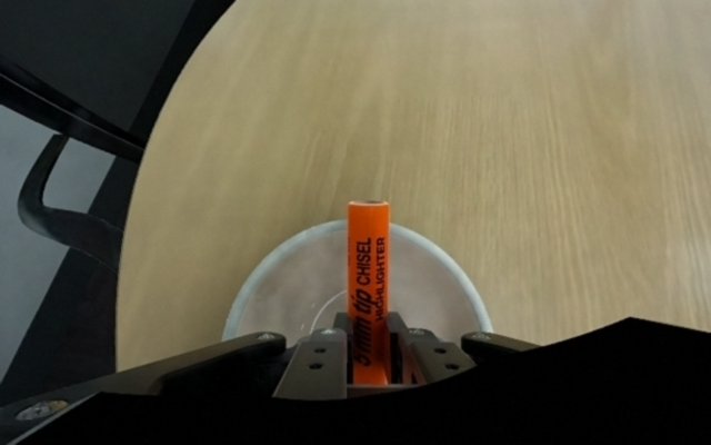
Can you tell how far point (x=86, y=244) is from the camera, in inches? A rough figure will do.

Approximately 13 in.

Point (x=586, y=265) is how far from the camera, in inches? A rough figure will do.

Approximately 9 in.

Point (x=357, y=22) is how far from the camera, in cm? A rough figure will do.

Around 30 cm.

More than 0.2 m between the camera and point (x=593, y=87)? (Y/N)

Y

